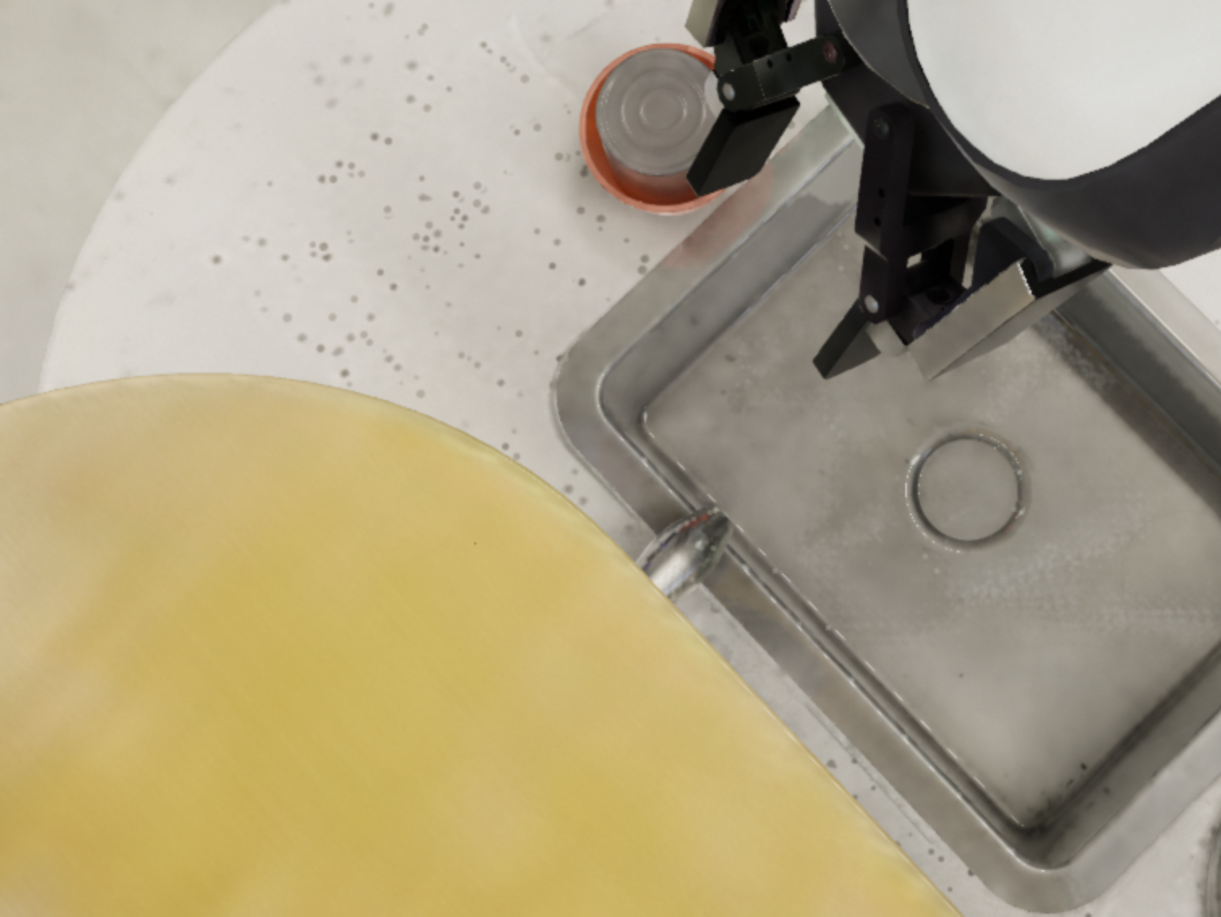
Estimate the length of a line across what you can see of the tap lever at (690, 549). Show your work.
True size ≈ 2.1 cm
Opposite edges: (667, 526), (712, 571)
Apparent size = √((712 - 667)² + (571 - 526)²) = 64 px
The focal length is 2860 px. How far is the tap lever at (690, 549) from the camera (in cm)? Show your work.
Depth = focal length × true size / apparent size = 2860 × 2.1 / 64 = 93.8 cm
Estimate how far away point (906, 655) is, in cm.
102.3
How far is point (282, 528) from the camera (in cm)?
54.8
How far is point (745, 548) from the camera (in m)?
1.03
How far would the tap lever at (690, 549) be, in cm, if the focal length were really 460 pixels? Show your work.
Depth = focal length × true size / apparent size = 460 × 2.1 / 64 = 15.1 cm
